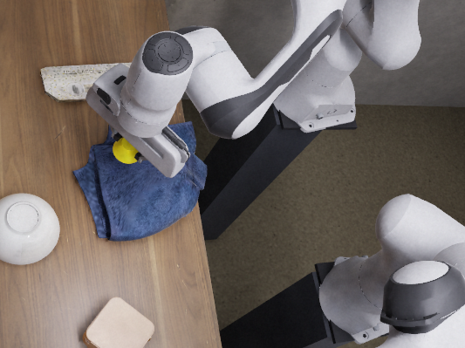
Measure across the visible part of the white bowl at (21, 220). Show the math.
True size ≈ 13.1 cm
Edges: (20, 193), (20, 265)
Size in the image = 265 - 193 = 72 px
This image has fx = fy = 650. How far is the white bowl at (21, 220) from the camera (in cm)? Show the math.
Depth = focal length * true size / size in the image = 650 * 13.1 / 72 = 118.3 cm
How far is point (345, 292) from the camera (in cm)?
129.5
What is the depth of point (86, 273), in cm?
123.1
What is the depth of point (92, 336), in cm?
113.6
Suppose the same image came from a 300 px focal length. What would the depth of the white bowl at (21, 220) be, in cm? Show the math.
Depth = focal length * true size / size in the image = 300 * 13.1 / 72 = 54.6 cm
